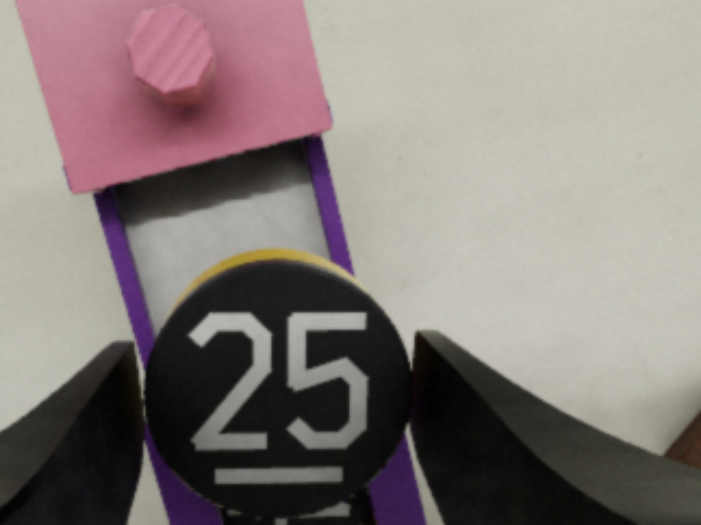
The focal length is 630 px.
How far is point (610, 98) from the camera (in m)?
0.281
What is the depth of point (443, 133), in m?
0.280
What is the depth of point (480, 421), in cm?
9.1
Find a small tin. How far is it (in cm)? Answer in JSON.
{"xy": [283, 372], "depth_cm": 11.5}
